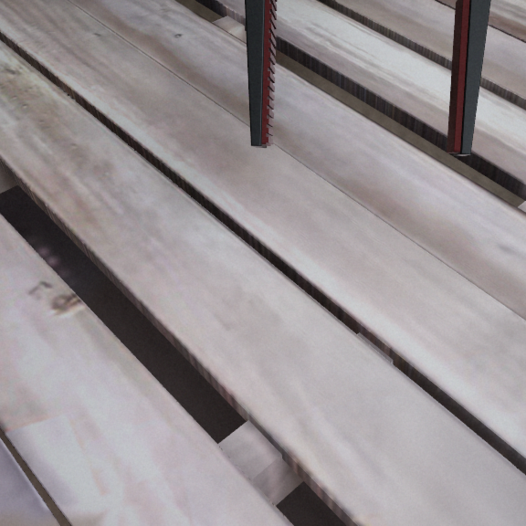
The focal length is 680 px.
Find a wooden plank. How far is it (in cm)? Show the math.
Pixel: (215, 277)
Endpoints: (205, 378), (289, 278)
Apparent span = sqrt((289 - 205)^2 + (378 - 278)^2) = 131 px
True span ≈ 7.5 cm
Depth = focal length * true span / apparent span = 680 * 7.5 / 131 = 38.9 cm
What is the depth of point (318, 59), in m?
0.553
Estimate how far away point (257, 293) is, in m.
0.386
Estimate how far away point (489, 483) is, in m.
0.313
